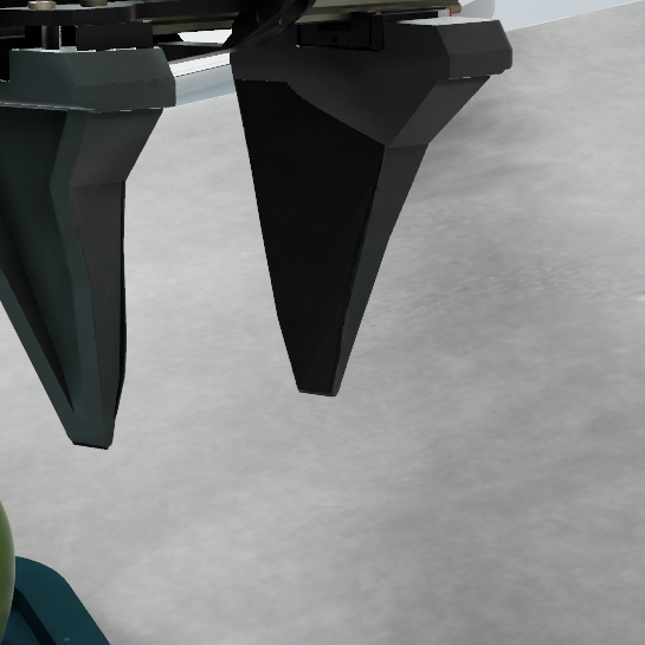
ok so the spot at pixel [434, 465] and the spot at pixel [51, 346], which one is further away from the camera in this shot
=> Farther: the spot at pixel [434, 465]
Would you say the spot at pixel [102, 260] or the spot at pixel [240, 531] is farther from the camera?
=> It would be the spot at pixel [240, 531].
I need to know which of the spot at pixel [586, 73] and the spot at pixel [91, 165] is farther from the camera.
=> The more distant is the spot at pixel [586, 73].
